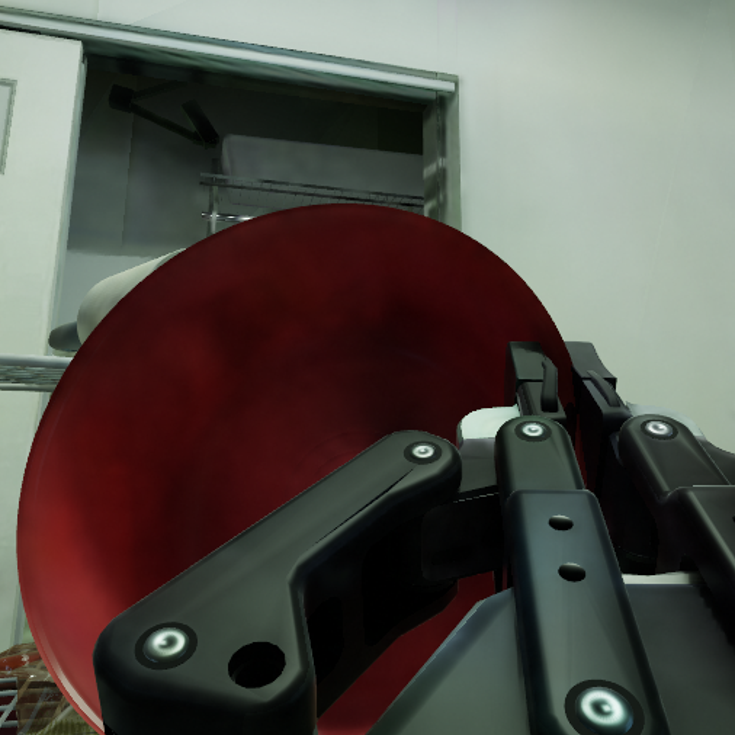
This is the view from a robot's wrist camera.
Measure how much further back the point at (x=442, y=548) is relative to the point at (x=282, y=651).

Approx. 35 mm

Measure how much further back the point at (x=318, y=279) is relative to the point at (x=26, y=478).

Approx. 30 mm

Measure how much further back the point at (x=706, y=160) is relative to the point at (x=132, y=543).

Approx. 1700 mm

How far from the camera would you say the point at (x=712, y=305) is?

Approx. 1825 mm

I want to know how far the point at (x=318, y=279) is from the point at (x=712, y=305).

Approx. 1844 mm

Roughly how far is the point at (x=442, y=548) from the point at (x=282, y=651) in the actual scene?

Approx. 40 mm

How much is the distance from the point at (x=132, y=543) to the point at (x=26, y=478)?

Approx. 33 mm

